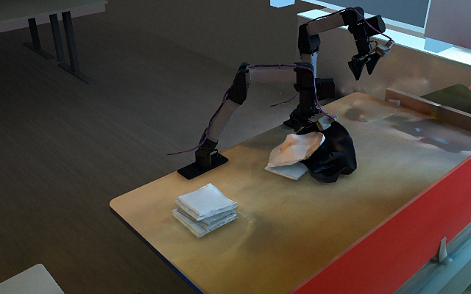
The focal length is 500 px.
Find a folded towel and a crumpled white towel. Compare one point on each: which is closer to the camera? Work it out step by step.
Folded towel: at (213, 199), depth ≈ 172.2 cm
Crumpled white towel: at (286, 153), depth ≈ 196.8 cm
Compare the depths: 172.2 < 196.8
Closer: folded towel
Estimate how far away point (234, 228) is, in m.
1.708
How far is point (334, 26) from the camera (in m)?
2.065
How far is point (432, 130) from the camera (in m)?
2.316
